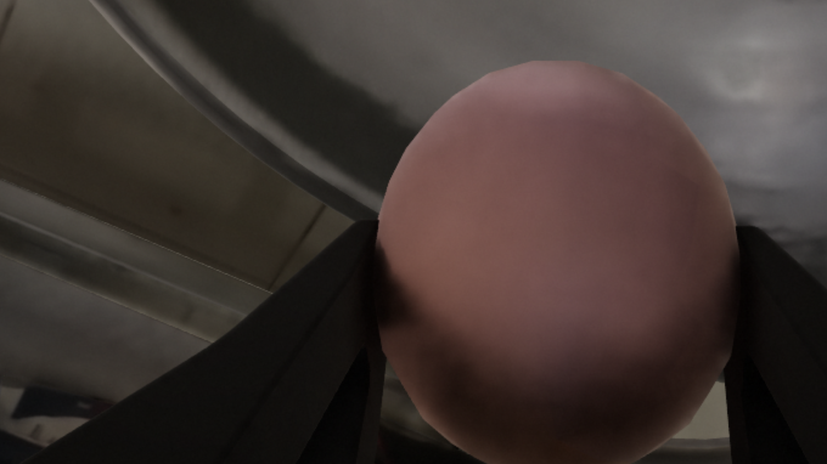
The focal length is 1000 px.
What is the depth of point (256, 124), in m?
0.202
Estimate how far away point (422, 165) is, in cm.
10.5
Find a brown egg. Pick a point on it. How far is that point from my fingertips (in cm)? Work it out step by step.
Where the fingertips would meet: at (554, 262), depth: about 11.8 cm
Brown egg: at (525, 311), depth: about 9.2 cm
Forward = object depth - fingertip depth = 9.2 - 11.8 = -2.6 cm
Right of the fingertips: about -0.4 cm
Down from the fingertips: about 0.1 cm
Straight-line distance = sqrt(forward^2 + right^2 + down^2) = sqrt((-2.6)^2 + (-0.4)^2 + 0.1^2) = 2.6 cm
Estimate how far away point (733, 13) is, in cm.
27.6
